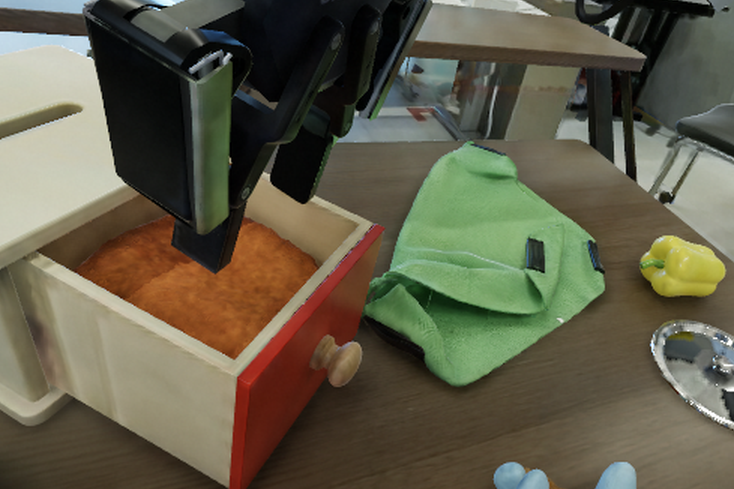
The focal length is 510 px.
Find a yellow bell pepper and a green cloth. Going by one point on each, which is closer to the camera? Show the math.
Yellow bell pepper: pixel (673, 255), depth ≈ 41.4 cm
Green cloth: pixel (446, 306), depth ≈ 36.9 cm
Comparison: 36.9 < 41.4
Closer to the camera: green cloth
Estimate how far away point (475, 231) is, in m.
0.445
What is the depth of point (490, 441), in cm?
29.0
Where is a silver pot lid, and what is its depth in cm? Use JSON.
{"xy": [686, 351], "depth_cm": 37.9}
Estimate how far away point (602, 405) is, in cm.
32.7
